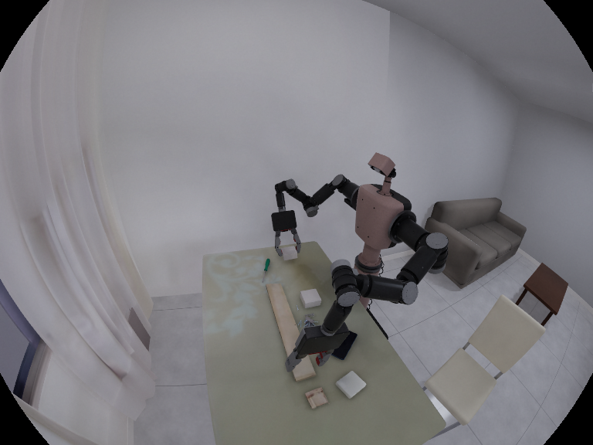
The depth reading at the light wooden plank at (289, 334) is 36 inches.
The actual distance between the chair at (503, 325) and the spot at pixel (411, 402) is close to 30 inches.
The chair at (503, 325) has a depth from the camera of 33 inches.
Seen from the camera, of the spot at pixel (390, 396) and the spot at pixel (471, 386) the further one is the spot at pixel (471, 386).
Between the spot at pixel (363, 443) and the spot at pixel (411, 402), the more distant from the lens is the spot at pixel (411, 402).
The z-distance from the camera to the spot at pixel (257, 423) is 22 inches.
